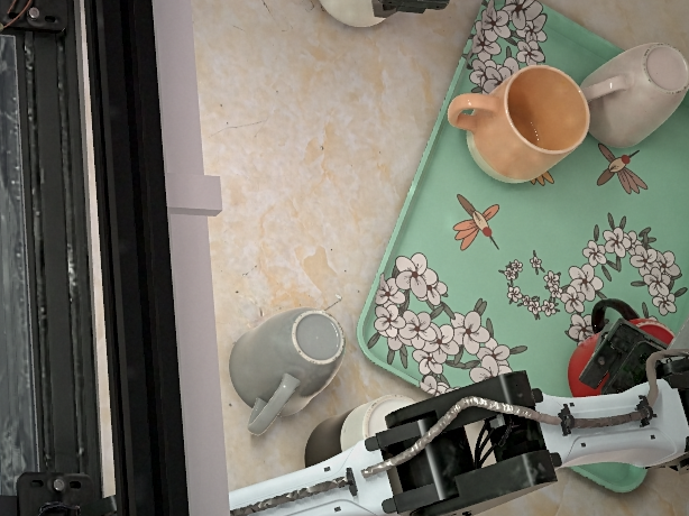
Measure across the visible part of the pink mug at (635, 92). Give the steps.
Actual size ≈ 7.8 cm
Edge pixels: (610, 59), (660, 125)
Size in the image = sqrt((660 - 610)^2 + (125 - 59)^2) = 83 px
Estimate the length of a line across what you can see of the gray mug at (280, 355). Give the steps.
Actual size ≈ 8.0 cm
Edge pixels: (261, 324), (308, 401)
Size in the image = sqrt((308 - 261)^2 + (401 - 324)^2) = 90 px
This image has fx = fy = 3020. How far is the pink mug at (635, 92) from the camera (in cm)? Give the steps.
Distance = focal length * actual size / size in the image = 3020 * 7.8 / 83 = 283.8 cm
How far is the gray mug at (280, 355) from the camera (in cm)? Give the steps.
Distance = focal length * actual size / size in the image = 3020 * 8.0 / 90 = 268.4 cm
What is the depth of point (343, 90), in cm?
281.2
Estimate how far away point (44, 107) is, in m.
2.682
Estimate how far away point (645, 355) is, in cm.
265.6
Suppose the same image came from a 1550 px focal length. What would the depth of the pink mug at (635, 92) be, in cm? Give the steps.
Distance = focal length * actual size / size in the image = 1550 * 7.8 / 83 = 145.7 cm
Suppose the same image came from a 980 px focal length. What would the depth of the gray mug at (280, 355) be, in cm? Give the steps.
Distance = focal length * actual size / size in the image = 980 * 8.0 / 90 = 87.1 cm
